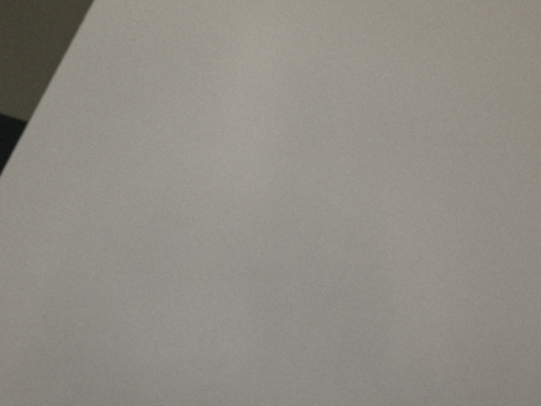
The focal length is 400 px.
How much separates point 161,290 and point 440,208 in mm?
209

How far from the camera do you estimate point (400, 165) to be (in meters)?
0.327

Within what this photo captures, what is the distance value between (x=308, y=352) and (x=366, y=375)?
34 mm

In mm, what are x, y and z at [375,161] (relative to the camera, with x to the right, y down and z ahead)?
(79, -32, 325)

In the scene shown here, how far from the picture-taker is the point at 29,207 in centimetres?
25.0

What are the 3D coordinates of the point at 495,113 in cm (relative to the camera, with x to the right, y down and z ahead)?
(19.6, -7.9, 38.0)

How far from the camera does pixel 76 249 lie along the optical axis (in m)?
0.241

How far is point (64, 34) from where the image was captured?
1.414 metres

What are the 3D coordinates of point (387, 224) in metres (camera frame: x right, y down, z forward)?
(0.080, 0.015, 0.294)

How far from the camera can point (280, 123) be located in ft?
1.080

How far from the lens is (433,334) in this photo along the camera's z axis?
0.840ft

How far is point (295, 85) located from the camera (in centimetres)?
35.7

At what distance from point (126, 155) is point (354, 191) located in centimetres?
17.0

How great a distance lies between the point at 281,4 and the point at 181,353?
35.6cm

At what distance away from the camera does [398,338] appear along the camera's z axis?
25.0 cm

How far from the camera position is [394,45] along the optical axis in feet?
1.354
